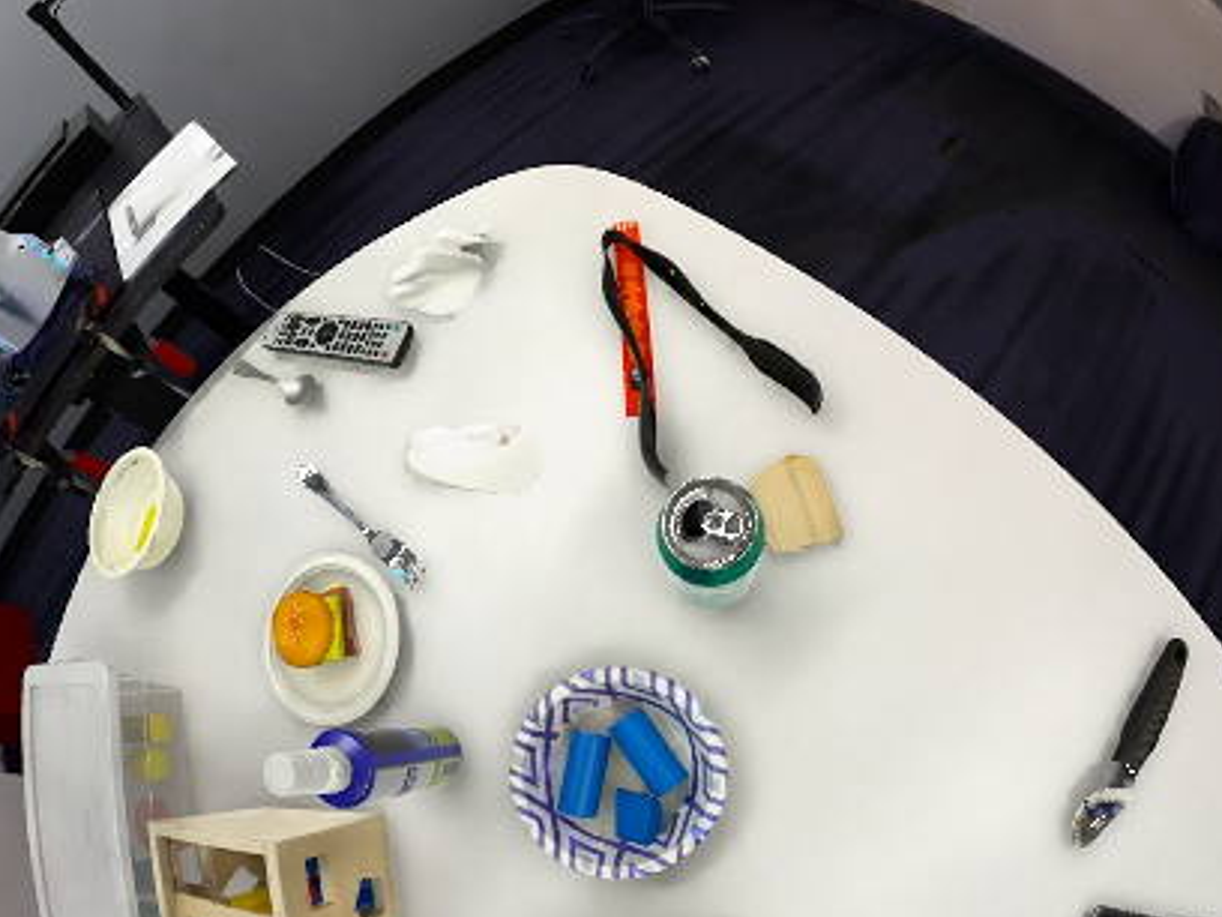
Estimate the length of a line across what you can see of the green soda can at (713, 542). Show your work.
Real span: about 6.1 cm
Edge pixels: (656, 542), (763, 542)
Span in the image = 763 - 656 = 107 px
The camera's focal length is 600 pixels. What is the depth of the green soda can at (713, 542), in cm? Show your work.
Depth = focal length * real span / span in the image = 600 * 6.1 / 107 = 34.2 cm
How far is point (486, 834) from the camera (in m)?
0.413
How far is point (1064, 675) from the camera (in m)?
0.319
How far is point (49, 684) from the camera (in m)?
0.448
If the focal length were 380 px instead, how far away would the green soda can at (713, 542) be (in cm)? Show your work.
Depth = focal length * real span / span in the image = 380 * 6.1 / 107 = 21.7 cm
